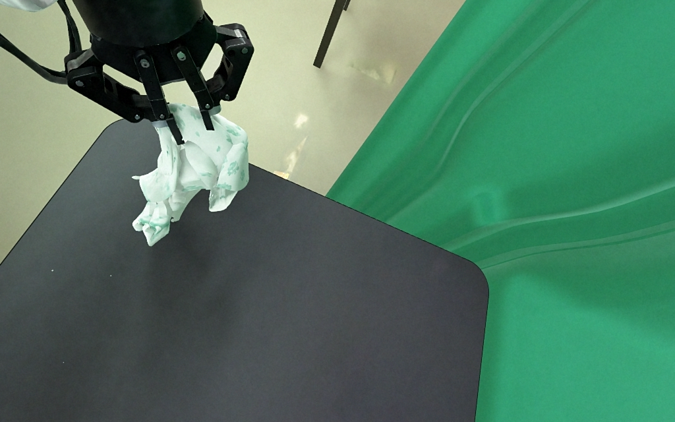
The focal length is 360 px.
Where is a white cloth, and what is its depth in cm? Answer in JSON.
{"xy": [187, 164], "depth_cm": 35.6}
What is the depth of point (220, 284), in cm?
51.1
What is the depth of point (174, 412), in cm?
44.3
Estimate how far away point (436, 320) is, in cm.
59.8
